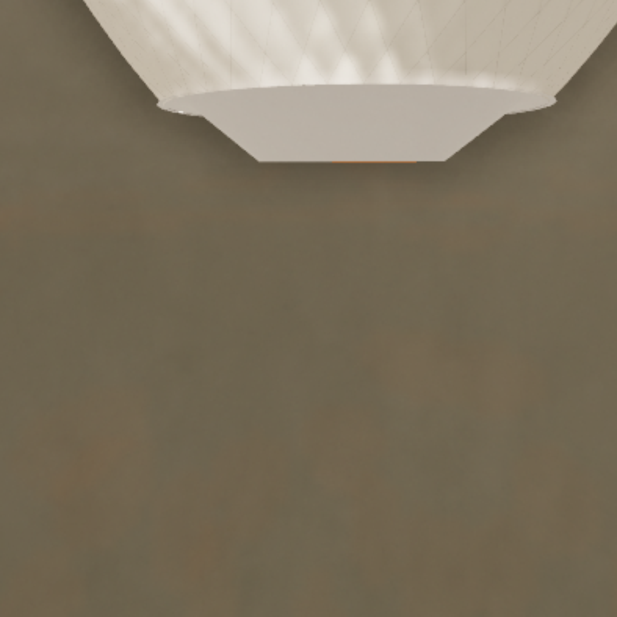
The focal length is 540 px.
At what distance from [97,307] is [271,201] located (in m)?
0.028

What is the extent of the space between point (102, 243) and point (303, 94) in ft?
0.149

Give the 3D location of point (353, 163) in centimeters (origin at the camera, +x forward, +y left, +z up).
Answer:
(7.8, -0.6, 2.1)

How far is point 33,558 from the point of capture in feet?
0.212

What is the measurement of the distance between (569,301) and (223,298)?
4.7 cm

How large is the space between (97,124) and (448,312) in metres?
0.053

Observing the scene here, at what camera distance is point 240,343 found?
0.082 metres

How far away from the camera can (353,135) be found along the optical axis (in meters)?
0.032

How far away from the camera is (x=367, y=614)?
98 mm

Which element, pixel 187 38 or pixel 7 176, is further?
pixel 7 176

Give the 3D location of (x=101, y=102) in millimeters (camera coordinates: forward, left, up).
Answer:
(64, 25, 25)

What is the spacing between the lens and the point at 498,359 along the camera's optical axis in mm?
77

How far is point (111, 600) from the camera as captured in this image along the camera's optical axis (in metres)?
0.078

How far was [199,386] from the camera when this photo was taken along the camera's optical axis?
0.081 meters

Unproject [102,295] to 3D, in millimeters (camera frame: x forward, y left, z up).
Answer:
(69, 26, 2)

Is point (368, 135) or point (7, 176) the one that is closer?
point (368, 135)

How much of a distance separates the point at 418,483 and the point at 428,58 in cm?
7.5

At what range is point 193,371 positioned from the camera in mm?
80

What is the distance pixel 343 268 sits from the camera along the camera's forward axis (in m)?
0.082

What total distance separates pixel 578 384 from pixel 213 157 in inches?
2.23
